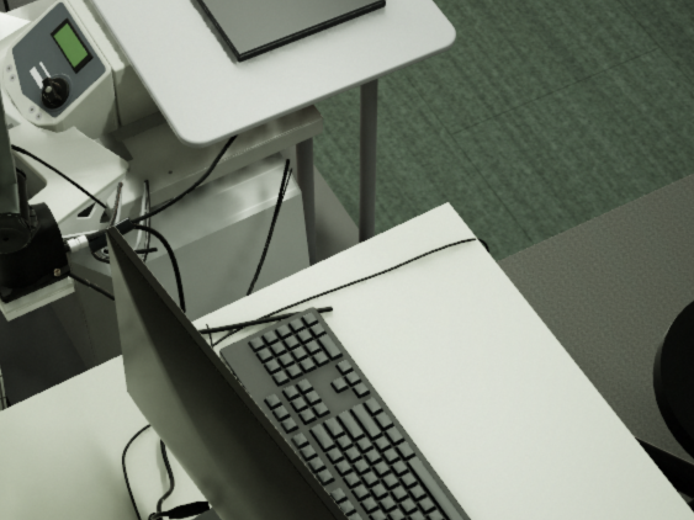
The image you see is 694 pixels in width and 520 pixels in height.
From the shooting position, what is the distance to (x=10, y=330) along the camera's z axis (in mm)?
2695

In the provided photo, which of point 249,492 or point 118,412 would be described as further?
point 118,412

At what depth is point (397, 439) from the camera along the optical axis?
1951 millimetres

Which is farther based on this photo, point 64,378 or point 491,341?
point 64,378

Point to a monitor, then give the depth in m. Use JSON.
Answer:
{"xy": [154, 328], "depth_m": 1.614}

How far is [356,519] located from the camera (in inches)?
74.09

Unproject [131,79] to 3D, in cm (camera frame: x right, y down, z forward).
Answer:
(-29.5, -24.7, 225.8)

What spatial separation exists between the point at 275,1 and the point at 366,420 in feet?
2.077

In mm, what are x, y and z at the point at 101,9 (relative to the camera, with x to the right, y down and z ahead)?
(-337, -345, 2269)

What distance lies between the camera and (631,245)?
307.8cm

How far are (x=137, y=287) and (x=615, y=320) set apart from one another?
60.16 inches

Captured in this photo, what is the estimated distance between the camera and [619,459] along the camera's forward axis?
6.453 ft

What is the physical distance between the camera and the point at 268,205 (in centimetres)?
242.3

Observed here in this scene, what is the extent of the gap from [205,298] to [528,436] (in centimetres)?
67.2

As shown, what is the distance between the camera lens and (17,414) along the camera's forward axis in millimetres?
1968

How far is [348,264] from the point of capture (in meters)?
2.115

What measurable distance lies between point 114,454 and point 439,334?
16.85 inches

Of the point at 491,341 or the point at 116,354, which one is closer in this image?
the point at 491,341
